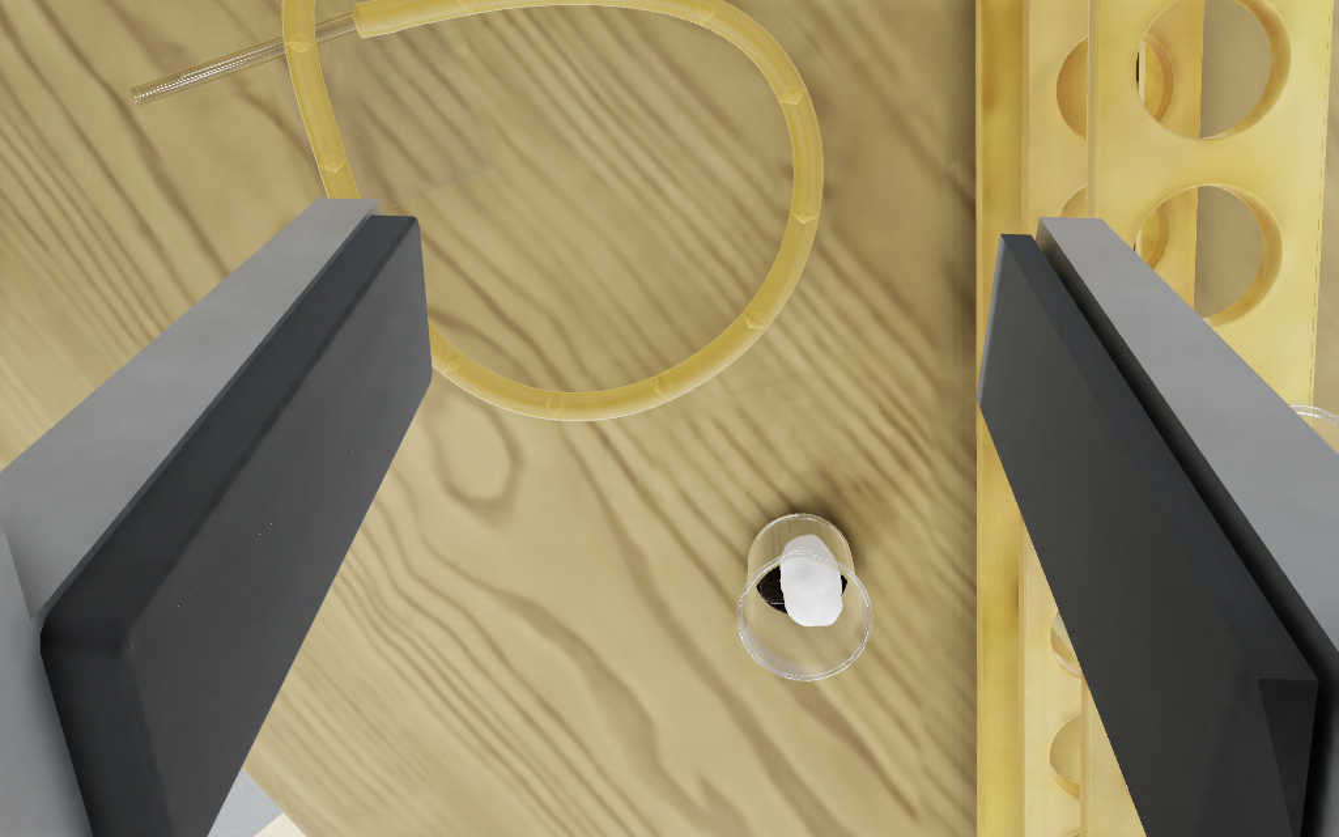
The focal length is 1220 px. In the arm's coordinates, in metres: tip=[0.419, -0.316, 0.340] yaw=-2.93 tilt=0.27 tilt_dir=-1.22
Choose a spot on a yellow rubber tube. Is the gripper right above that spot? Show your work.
Yellow rubber tube: at (794, 105)
Going straight down, the gripper lands at: (752, 186)
Gap right in the picture ≈ 0.011 m
Gap up in the picture ≈ 0.023 m
Picture right, in the arm's axes = (cos(yaw), sin(yaw)) = (cos(-2.93), sin(-2.93)) = (-0.978, -0.210)
Picture up, in the arm's axes = (-sin(yaw), cos(yaw)) = (0.210, -0.978)
Move = gap right · picture right + gap up · picture up = 0.011 · (-0.978, -0.210) + 0.023 · (0.210, -0.978) = (-0.006, -0.025) m
Goal = tip + move = (0.419, -0.316) + (-0.006, -0.025) = (0.413, -0.341) m
Distance to move = √((-0.006)² + (-0.025)²) = 0.026 m
Lined up (within 0.02 m)? 0.026 ≥ 0.02, so no
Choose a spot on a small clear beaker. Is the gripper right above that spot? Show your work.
Small clear beaker: at (813, 535)
Going straight down, the gripper lands at: (752, 186)
Gap right in the picture ≈ 0.023 m
Gap up in the picture ≈ -0.102 m
Picture right, in the arm's axes = (cos(yaw), sin(yaw)) = (cos(-2.93), sin(-2.93)) = (-0.978, -0.210)
Picture up, in the arm's axes = (-sin(yaw), cos(yaw)) = (0.210, -0.978)
Move = gap right · picture right + gap up · picture up = 0.023 · (-0.978, -0.210) + (-0.102) · (0.210, -0.978) = (-0.044, 0.095) m
Goal = tip + move = (0.419, -0.316) + (-0.044, 0.095) = (0.375, -0.221) m
Distance to move = √((-0.044)² + 0.095²) = 0.105 m
Lined up (within 0.02 m)? 0.105 ≥ 0.02, so no
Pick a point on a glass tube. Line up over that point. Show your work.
Glass tube: at (264, 54)
Going straight down, the gripper lands at: (752, 186)
Gap right in the picture ≈ -0.147 m
Gap up in the picture ≈ 0.035 m
Picture right, in the arm's axes = (cos(yaw), sin(yaw)) = (cos(-2.93), sin(-2.93)) = (-0.978, -0.210)
Picture up, in the arm's axes = (-sin(yaw), cos(yaw)) = (0.210, -0.978)
Move = gap right · picture right + gap up · picture up = -0.147 · (-0.978, -0.210) + 0.035 · (0.210, -0.978) = (0.151, -0.003) m
Goal = tip + move = (0.419, -0.316) + (0.151, -0.003) = (0.570, -0.319) m
Distance to move = √(0.151² + (-0.003)²) = 0.151 m
Lined up before the move (within 0.02 m)? 0.151 ≥ 0.02, so no
